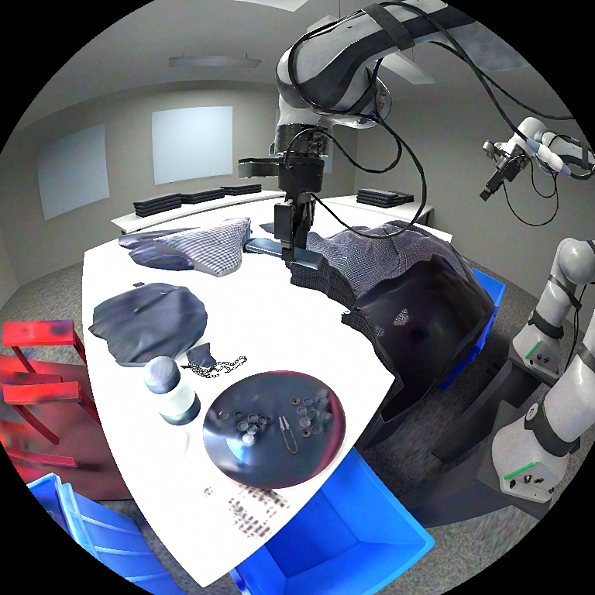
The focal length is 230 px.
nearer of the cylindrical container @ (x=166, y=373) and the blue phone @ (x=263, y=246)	cylindrical container
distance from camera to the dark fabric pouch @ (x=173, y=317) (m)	0.528
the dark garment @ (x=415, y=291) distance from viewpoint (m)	0.532
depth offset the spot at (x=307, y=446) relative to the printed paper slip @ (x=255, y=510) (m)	0.098
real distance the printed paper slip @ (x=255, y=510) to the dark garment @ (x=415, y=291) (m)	0.579
